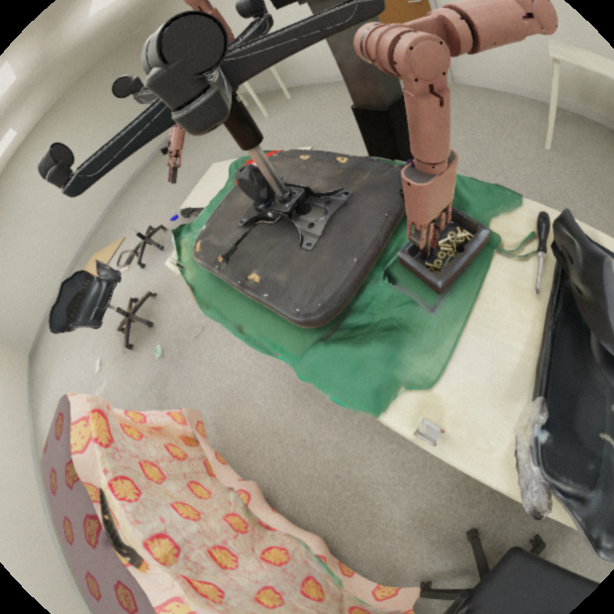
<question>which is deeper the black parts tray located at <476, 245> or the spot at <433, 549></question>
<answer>spot at <433, 549></answer>
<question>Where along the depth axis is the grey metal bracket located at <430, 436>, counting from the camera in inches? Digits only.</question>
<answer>14.6</answer>
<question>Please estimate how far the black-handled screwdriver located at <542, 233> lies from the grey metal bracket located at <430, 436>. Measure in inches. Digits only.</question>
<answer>17.4</answer>
